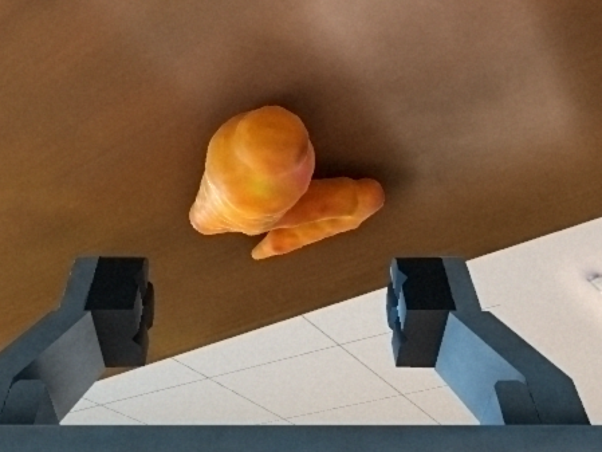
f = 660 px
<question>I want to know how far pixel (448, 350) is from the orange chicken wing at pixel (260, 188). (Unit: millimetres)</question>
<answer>roughly 58 mm</answer>
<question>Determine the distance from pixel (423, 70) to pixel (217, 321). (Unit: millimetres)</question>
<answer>roughly 147 mm</answer>
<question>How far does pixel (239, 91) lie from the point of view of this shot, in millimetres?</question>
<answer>roughly 166 mm</answer>
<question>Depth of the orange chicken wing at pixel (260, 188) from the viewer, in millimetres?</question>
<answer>roughly 158 mm</answer>
